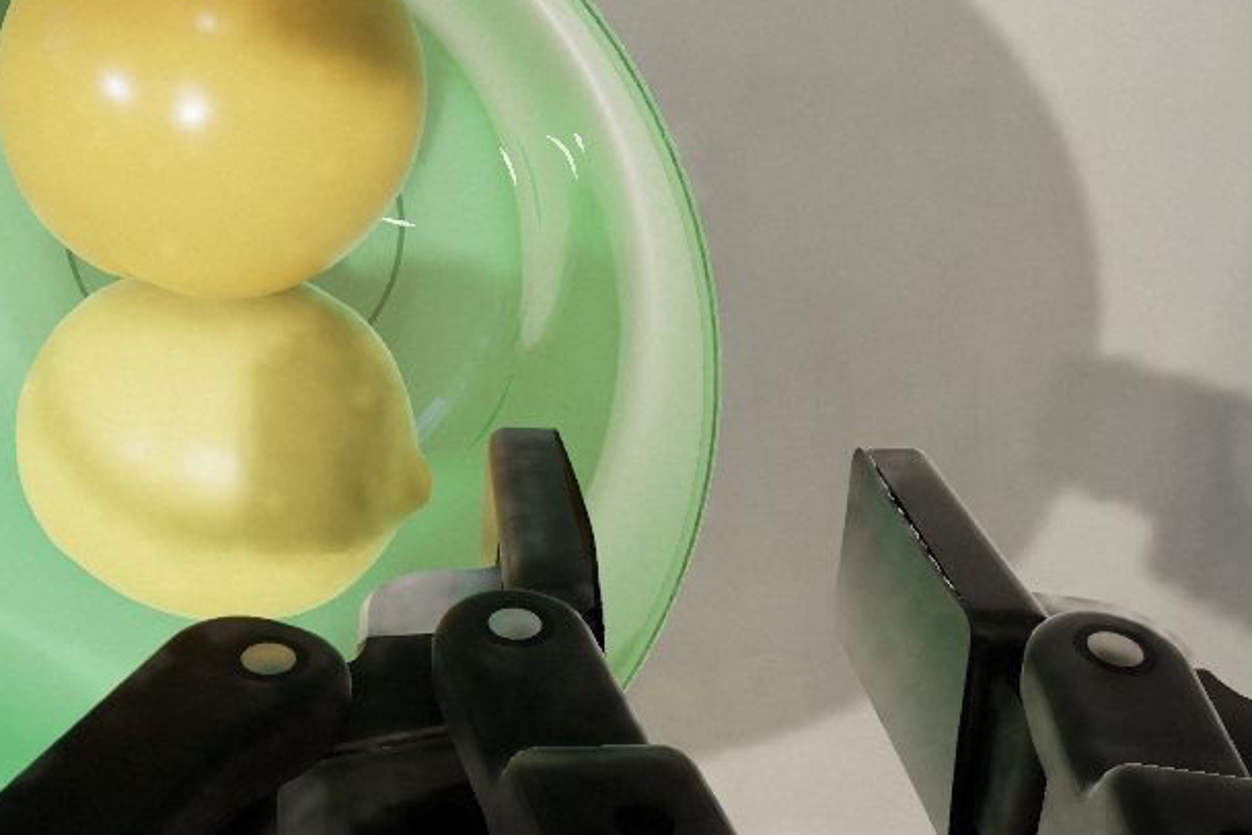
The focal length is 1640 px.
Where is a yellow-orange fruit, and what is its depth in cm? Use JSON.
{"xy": [165, 153], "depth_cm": 20.9}
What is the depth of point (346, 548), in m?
0.236
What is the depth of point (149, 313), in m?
0.237
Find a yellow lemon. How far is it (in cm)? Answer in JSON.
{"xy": [317, 443], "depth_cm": 23.0}
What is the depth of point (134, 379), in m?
0.230
